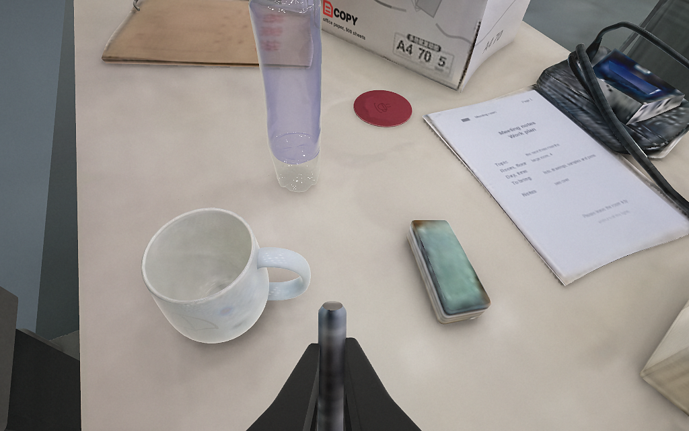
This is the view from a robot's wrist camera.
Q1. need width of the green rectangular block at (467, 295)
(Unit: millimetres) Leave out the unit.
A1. 50

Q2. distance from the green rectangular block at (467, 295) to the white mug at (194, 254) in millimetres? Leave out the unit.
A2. 255

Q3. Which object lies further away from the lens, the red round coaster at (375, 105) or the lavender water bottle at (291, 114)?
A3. red round coaster

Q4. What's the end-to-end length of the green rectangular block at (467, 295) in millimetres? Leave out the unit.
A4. 106

